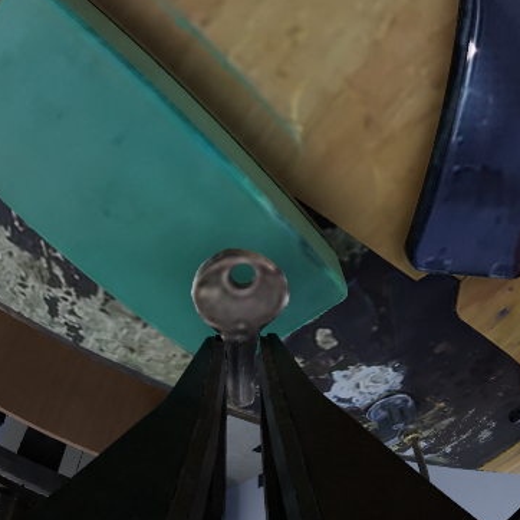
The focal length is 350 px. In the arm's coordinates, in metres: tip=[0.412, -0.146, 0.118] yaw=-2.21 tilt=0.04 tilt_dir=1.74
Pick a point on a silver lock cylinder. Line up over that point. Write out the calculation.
Silver lock cylinder: at (408, 428)
Going straight down, the gripper lands at: (243, 303)
Gap right in the picture ~ 0.104 m
Gap up in the picture ~ -0.117 m
Picture right, in the arm's axes = (cos(yaw), sin(yaw)) = (cos(-2.21), sin(-2.21)) = (-0.597, -0.803)
Picture up, in the arm's axes = (-sin(yaw), cos(yaw)) = (0.803, -0.597)
Move = gap right * picture right + gap up * picture up = 0.104 * (-0.597, -0.803) + (-0.117) * (0.803, -0.597) = (-0.156, -0.014) m
New position = tip + move = (0.412, -0.146) + (-0.156, -0.014) = (0.256, -0.160) m
Length of the move = sqrt((-0.156)**2 + (-0.014)**2) = 0.157 m
Lined up to begin with (within 0.02 m)? 0.157 >= 0.02, so no
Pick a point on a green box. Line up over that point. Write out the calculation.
Green box: at (53, 68)
Going straight down, the gripper lands at: (243, 303)
Gap right in the picture ~ -0.051 m
Gap up in the picture ~ 0.080 m
Picture right, in the arm's axes = (cos(yaw), sin(yaw)) = (cos(-2.21), sin(-2.21)) = (-0.597, -0.803)
Picture up, in the arm's axes = (-sin(yaw), cos(yaw)) = (0.803, -0.597)
Move = gap right * picture right + gap up * picture up = -0.051 * (-0.597, -0.803) + 0.080 * (0.803, -0.597) = (0.095, -0.007) m
New position = tip + move = (0.412, -0.146) + (0.095, -0.007) = (0.507, -0.153) m
Length of the move = sqrt(0.095**2 + (-0.007)**2) = 0.095 m
Lined up to begin with (within 0.02 m)? 0.095 >= 0.02, so no
